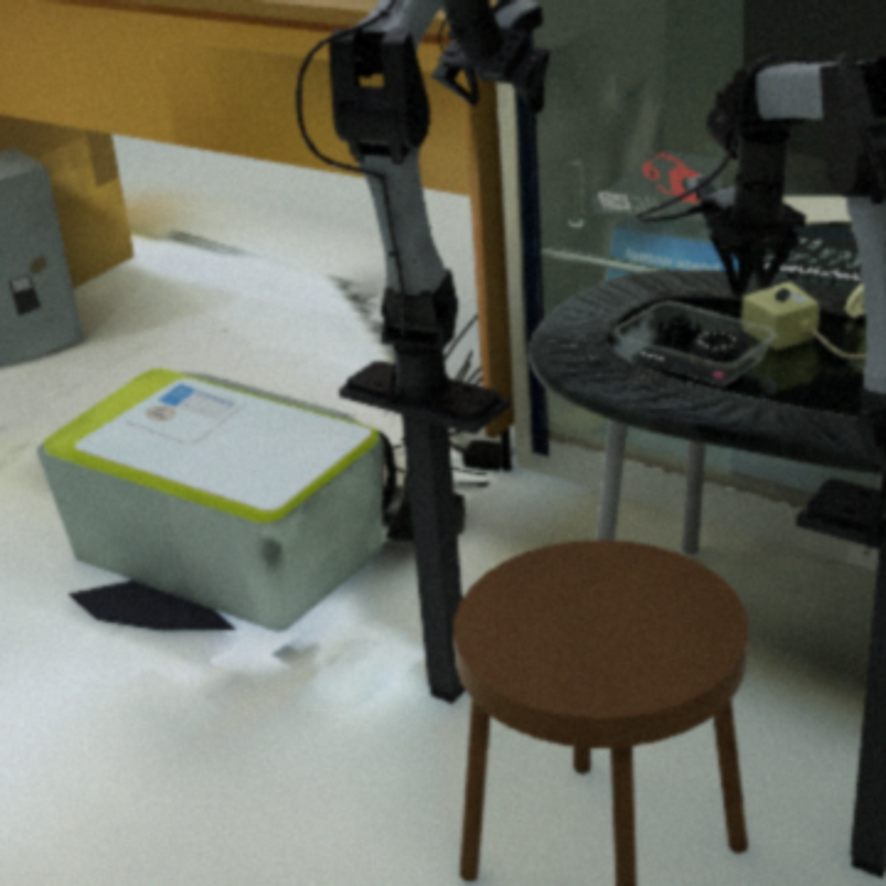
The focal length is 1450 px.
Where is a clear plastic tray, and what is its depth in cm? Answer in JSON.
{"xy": [643, 335], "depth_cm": 193.6}
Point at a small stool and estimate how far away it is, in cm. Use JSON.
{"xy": [623, 628], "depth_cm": 156.8}
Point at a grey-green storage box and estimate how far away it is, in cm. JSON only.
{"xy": [173, 493], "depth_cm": 216.8}
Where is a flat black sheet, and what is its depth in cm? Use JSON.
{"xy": [121, 611], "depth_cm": 228.6}
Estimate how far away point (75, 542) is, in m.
2.398
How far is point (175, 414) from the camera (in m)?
2.368
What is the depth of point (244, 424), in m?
2.322
